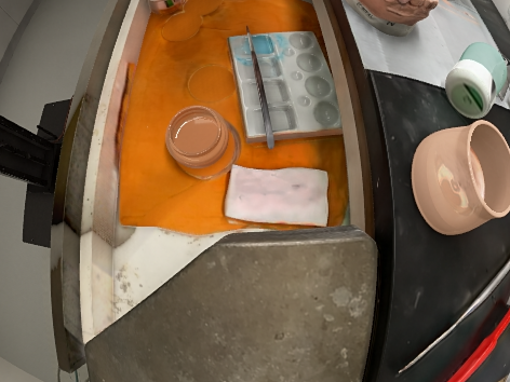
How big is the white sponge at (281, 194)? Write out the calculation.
Real size: about 11.8 cm
Edge pixels: (227, 191), (327, 197)
Size in pixels = sqrt((327 - 227)^2 + (197 - 191)^2) = 100 px
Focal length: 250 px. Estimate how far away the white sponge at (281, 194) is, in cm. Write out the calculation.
Depth = focal length * real size / size in pixels = 250 * 11.8 / 100 = 29.5 cm
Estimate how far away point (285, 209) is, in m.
0.280
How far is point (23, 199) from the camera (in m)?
1.140
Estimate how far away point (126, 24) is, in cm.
32.4
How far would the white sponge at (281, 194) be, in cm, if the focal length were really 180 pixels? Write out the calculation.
Depth = focal length * real size / size in pixels = 180 * 11.8 / 100 = 21.2 cm
